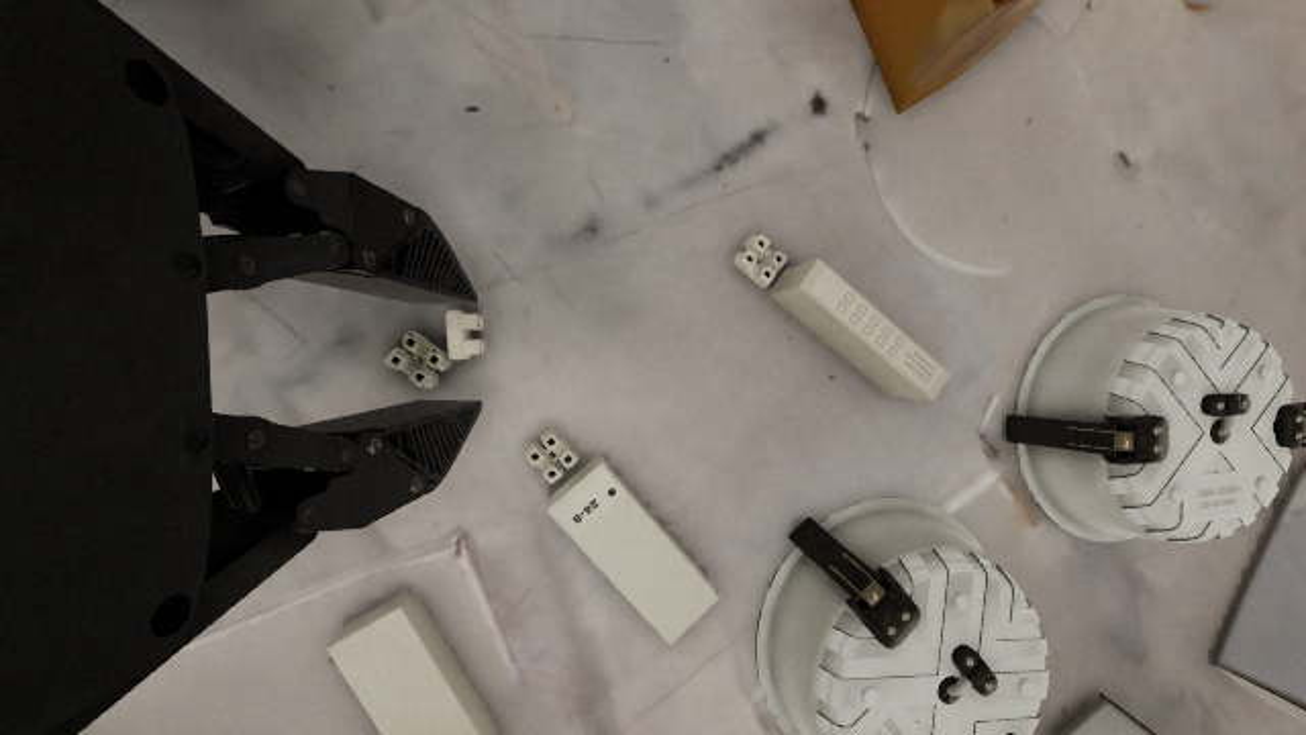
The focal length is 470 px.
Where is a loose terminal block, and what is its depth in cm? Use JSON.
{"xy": [417, 376], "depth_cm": 21.7}
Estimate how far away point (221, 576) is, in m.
0.088
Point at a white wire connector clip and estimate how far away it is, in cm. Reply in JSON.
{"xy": [462, 348], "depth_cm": 21.5}
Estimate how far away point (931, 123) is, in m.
0.278
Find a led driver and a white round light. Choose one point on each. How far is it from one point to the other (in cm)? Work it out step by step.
Led driver: pixel (664, 586), depth: about 23.7 cm
White round light: pixel (1196, 388), depth: about 25.8 cm
Gap in the image plane: about 30.8 cm
Depth gap = 25.8 - 23.7 = 2.1 cm
Total distance = sqrt(gap in the image plane^2 + depth gap^2) = sqrt(30.8^2 + 2.1^2) = 30.9 cm
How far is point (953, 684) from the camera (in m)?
0.232
